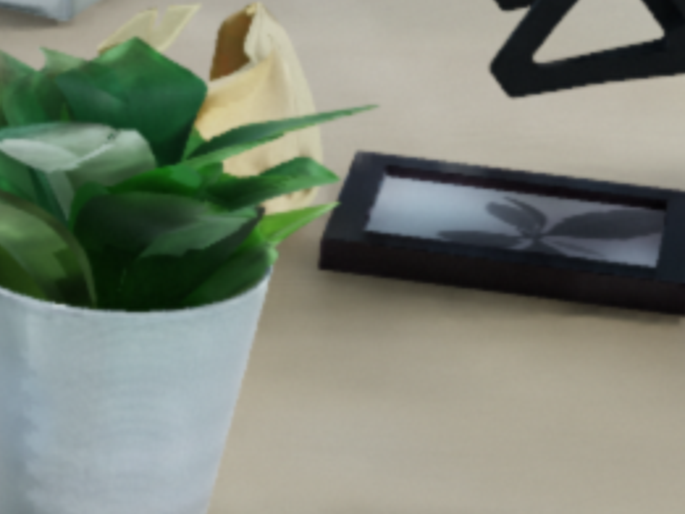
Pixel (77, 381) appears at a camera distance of 1.37 metres.
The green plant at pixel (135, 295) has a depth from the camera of 1.40 metres.
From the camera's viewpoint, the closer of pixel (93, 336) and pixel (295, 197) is pixel (93, 336).
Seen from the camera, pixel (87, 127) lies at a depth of 1.35 metres.
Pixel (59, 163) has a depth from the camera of 1.36 metres.
